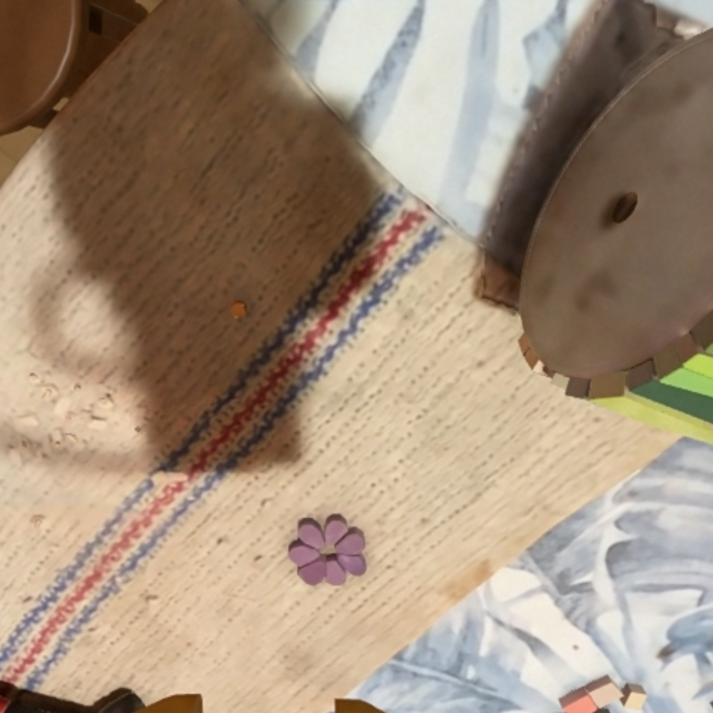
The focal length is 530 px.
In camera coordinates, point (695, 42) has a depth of 14 cm.
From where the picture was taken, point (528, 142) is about 19 cm away.
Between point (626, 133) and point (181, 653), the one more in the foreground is point (626, 133).
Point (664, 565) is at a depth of 28 cm.
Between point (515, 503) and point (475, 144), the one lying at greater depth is point (515, 503).
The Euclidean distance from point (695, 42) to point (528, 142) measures 6 cm.
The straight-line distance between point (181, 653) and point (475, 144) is 28 cm.
